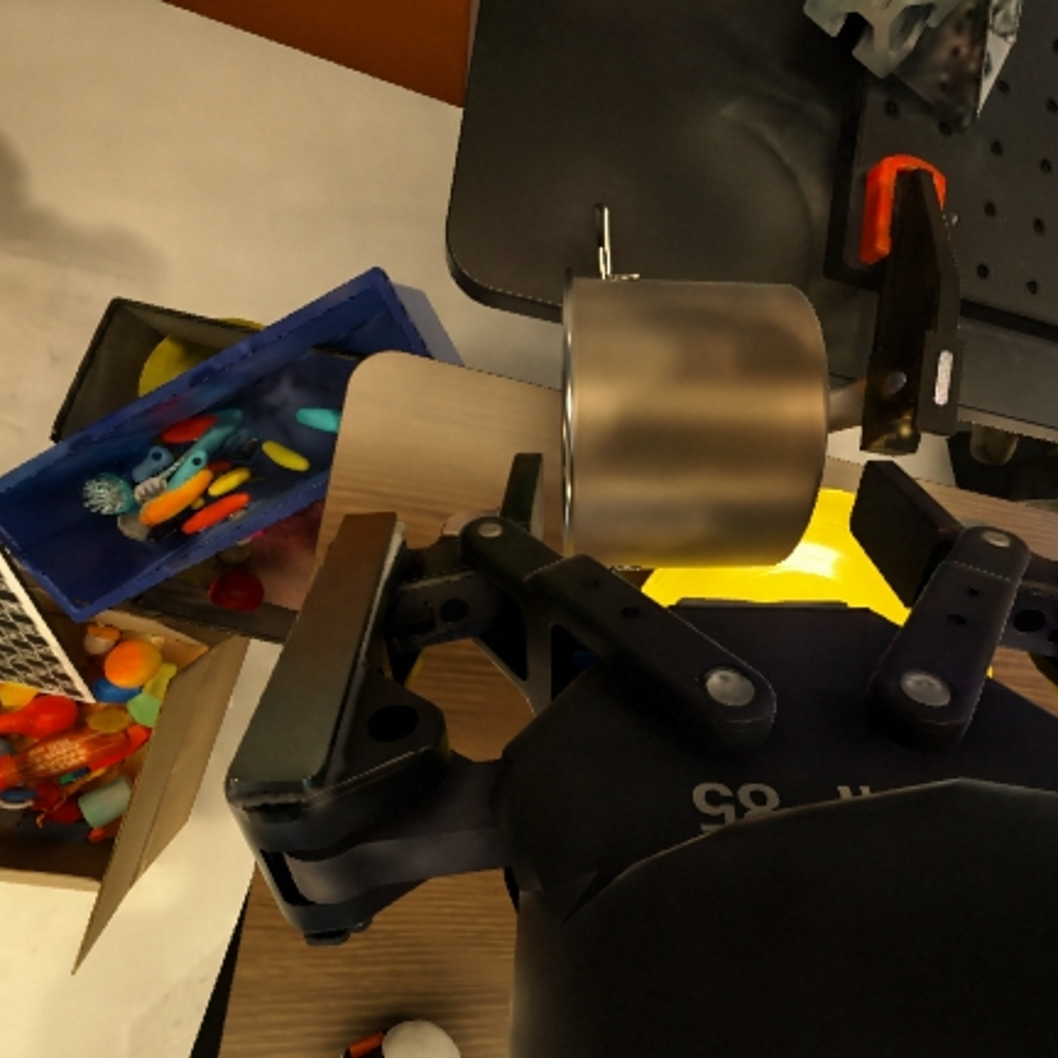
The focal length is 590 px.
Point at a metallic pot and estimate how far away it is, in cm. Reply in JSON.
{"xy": [662, 393], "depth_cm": 14.9}
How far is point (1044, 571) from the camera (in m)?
0.12
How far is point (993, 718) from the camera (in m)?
0.08
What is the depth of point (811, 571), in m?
0.26
